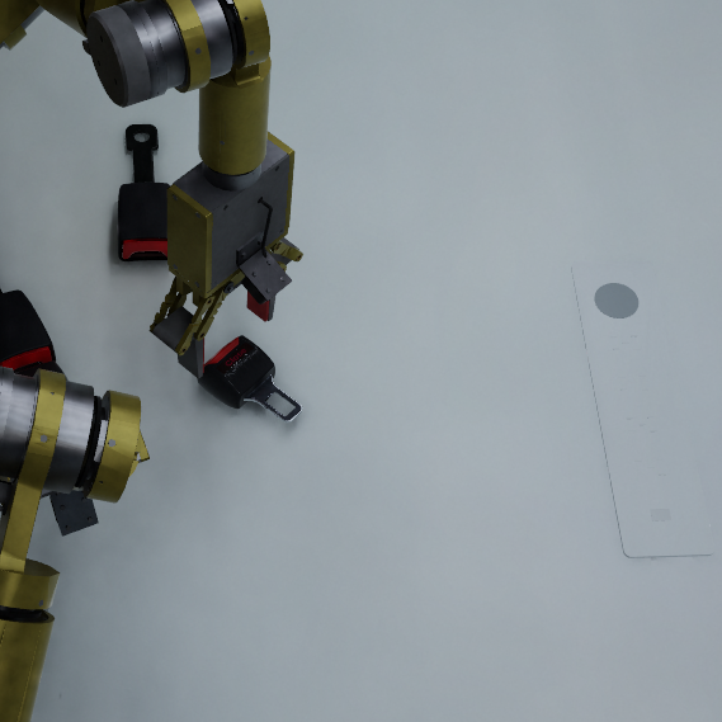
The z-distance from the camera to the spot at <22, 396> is 1.0 m.
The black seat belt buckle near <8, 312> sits 1.5 m from the camera.
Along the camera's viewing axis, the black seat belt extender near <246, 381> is 1.5 m out.
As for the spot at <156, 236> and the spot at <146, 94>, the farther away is the spot at <156, 236>.
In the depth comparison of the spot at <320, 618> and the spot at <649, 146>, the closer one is the spot at <320, 618>.
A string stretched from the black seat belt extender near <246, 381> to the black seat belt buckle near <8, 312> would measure 0.2 m.
